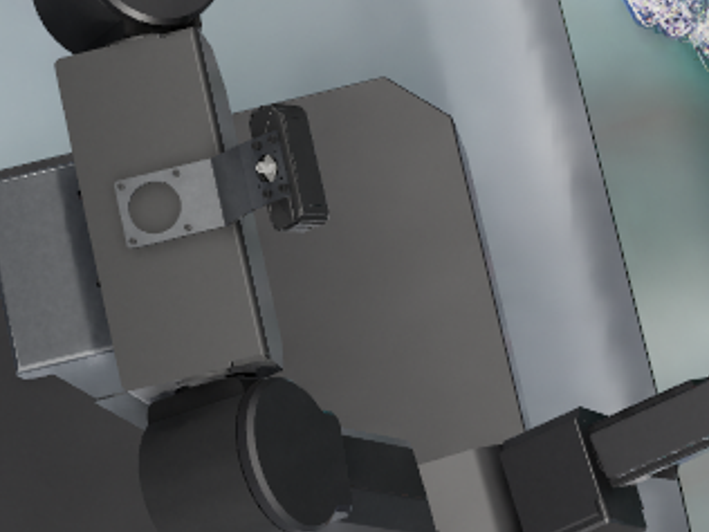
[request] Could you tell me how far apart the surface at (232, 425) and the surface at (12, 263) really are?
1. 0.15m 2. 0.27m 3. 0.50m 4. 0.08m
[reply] 2
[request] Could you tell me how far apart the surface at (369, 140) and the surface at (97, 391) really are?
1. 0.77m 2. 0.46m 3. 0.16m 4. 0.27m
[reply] 1
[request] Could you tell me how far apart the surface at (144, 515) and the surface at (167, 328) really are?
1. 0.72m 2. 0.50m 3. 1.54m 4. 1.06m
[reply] 4
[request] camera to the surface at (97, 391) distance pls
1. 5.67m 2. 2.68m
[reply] 2
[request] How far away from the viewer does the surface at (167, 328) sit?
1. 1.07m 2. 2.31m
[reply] 2
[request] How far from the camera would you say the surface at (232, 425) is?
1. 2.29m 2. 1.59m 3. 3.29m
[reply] 1
